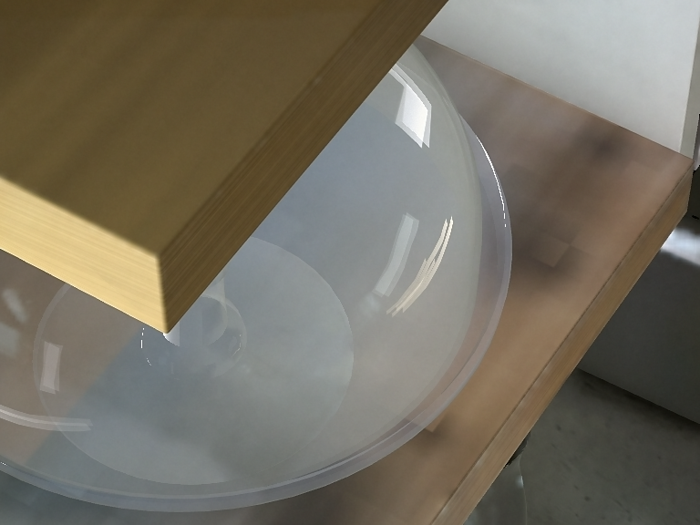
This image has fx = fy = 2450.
- the spot at pixel (580,261) distance from the spot at pixel (688,180) (millimetres): 84
- larger camera distance the spot at pixel (59,247) or the spot at pixel (643,386): spot at pixel (643,386)
- less depth (the spot at pixel (96,59) vs the spot at pixel (688,180)): spot at pixel (96,59)
- camera range to the spot at pixel (580,261) (millimetres): 1159
- distance camera to the spot at pixel (592,162) (millimetres): 1199
